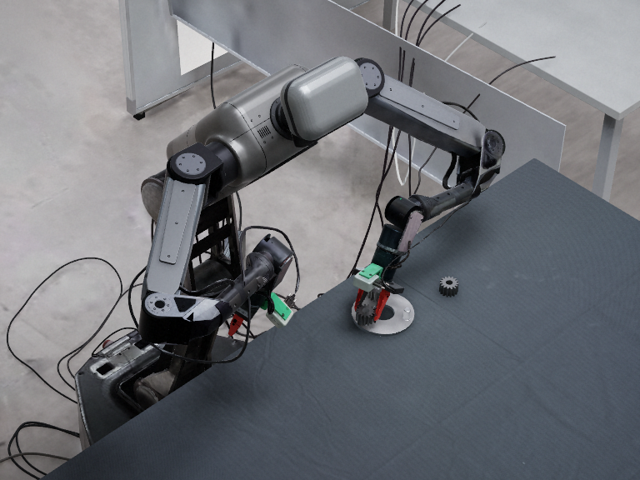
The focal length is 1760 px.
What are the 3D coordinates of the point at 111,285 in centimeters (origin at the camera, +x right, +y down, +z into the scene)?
(-62.0, 13.5, 522.0)

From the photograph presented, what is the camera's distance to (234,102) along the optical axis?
351.6 centimetres

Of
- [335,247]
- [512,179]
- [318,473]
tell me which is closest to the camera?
[318,473]

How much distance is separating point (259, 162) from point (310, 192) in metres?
2.07

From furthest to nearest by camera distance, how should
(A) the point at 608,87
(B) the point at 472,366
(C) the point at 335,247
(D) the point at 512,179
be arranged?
(C) the point at 335,247
(A) the point at 608,87
(D) the point at 512,179
(B) the point at 472,366

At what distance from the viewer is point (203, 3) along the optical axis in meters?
5.44

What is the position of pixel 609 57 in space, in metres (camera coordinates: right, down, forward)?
(0.802, -0.504, 4.868)

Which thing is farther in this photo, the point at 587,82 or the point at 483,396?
the point at 587,82

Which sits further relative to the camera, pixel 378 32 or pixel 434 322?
pixel 378 32

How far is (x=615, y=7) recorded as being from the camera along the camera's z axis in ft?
16.61

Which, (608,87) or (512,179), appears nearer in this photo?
(512,179)

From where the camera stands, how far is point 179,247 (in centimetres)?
331.0

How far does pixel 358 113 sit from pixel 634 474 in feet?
2.98

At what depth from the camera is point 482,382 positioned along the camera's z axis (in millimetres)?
3697

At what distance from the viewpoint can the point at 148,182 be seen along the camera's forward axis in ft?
12.77

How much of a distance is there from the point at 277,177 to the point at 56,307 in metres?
0.90

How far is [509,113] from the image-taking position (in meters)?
4.66

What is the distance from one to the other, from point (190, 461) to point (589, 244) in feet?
3.68

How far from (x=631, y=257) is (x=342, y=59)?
38.05 inches

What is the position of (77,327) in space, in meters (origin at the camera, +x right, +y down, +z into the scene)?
(-0.699, 0.254, 5.078)

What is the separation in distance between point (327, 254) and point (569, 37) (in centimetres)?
100.7

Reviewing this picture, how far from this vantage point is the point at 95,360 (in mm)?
4516

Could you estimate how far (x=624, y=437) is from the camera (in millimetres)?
3592
